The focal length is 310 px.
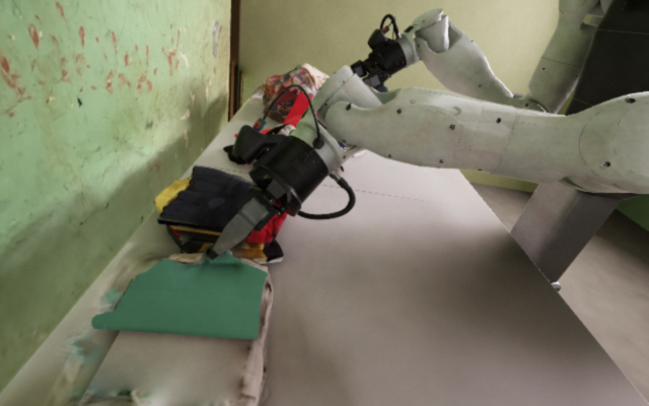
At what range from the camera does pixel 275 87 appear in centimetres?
102.0

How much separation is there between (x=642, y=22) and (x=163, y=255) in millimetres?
798

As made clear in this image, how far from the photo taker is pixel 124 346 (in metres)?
0.314

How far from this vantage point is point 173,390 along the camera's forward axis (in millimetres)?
289

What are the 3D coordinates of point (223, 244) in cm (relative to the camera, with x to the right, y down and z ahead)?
(-11.3, 4.6, 34.8)

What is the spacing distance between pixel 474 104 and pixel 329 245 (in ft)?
1.027

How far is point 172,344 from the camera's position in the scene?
325 millimetres

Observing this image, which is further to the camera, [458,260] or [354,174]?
[354,174]

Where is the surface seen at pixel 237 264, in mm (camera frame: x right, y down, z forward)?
(-101, 72, 362)

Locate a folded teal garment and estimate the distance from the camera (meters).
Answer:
[209, 299], 0.345 meters

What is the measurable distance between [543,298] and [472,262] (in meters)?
0.120

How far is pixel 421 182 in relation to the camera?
2.743 ft

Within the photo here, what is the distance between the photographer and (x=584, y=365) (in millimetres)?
425

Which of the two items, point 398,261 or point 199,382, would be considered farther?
point 398,261

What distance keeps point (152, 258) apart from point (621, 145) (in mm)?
574

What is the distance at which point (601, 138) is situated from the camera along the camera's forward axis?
1.004 ft

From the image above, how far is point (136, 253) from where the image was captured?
0.454 meters
